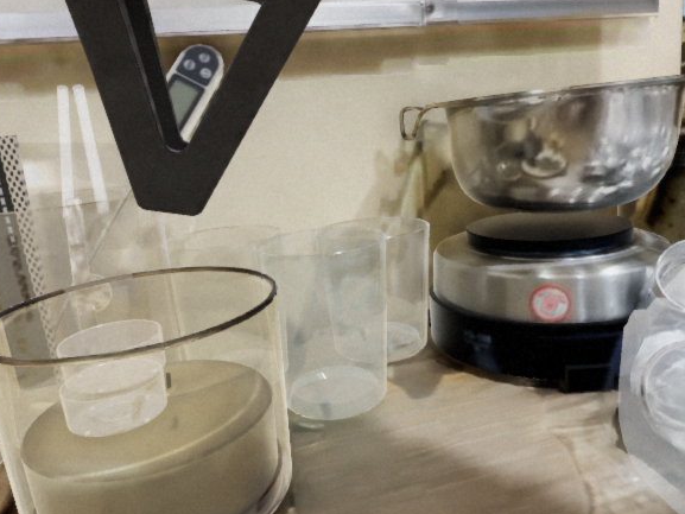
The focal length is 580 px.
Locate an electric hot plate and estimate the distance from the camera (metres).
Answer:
[498,316], 0.302 metres

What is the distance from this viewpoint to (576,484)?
0.220 meters

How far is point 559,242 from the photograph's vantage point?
0.300 meters

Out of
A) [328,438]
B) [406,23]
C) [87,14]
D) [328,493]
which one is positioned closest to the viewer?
[87,14]

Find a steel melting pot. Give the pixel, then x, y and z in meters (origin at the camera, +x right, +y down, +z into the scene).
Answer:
[616, 151], at (0.129, -0.050, 0.271)

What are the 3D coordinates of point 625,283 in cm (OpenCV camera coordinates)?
(14.0, 1.3, 28.5)

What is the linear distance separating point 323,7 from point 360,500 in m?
0.268

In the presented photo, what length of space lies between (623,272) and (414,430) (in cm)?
12.9

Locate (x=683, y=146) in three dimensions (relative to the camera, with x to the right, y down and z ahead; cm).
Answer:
(20.7, -6.7, 34.9)

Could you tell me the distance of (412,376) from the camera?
32.3 centimetres

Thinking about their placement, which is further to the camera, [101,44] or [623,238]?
[623,238]

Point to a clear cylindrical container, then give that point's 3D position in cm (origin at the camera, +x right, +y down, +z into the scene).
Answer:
[211,389], at (-4.1, 4.2, 18.3)

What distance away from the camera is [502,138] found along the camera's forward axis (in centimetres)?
28.7

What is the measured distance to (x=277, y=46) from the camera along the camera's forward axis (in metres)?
0.123

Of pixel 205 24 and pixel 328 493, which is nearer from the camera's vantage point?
pixel 328 493

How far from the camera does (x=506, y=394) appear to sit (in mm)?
294

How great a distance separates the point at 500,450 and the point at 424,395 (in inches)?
2.37

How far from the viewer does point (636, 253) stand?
298 mm

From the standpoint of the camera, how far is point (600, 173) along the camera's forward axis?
0.905 ft

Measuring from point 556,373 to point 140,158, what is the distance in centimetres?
23.8
